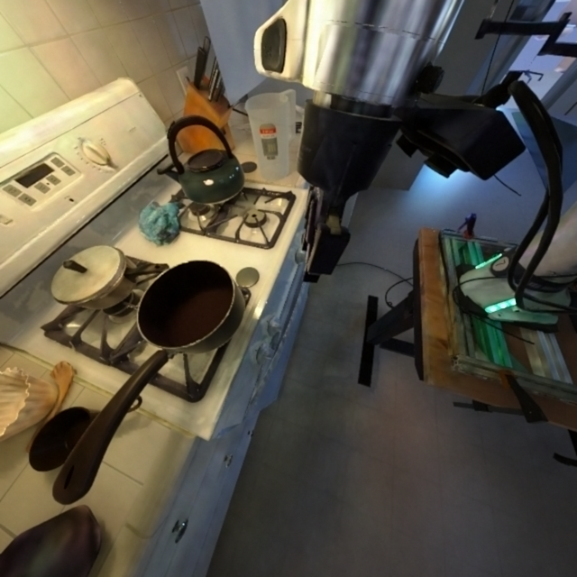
**camera to the plastic pitcher at (271, 152) distance pls**
23.3 in

**The teal cloth at (151, 228): how much farther than the dark saucepan at (182, 323)?**
5.0 in

**From where the camera sits, does pixel (335, 483) lie nearer than the burner grate at (272, 242)?**
no

**Give the depth of pixel (65, 286) relative to the camera.**
15.4 in

**please estimate depth for pixel (125, 518)**
10.7 in

**Is pixel (141, 472) at a shallower depth than pixel (295, 262)?**
yes

**How far is pixel (315, 370) from where the picture was taken?**
46.5 in

